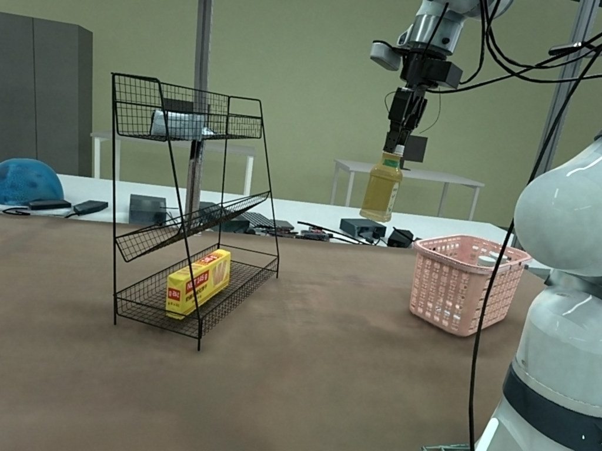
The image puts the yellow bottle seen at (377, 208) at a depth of 82 cm.
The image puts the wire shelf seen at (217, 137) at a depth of 88 cm.
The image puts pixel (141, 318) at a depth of 79 cm.
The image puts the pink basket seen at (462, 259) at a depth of 111 cm.
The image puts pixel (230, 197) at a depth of 205 cm.
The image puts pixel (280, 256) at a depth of 125 cm.
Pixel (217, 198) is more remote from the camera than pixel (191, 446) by 146 cm.
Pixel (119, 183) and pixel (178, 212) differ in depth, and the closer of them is pixel (178, 212).
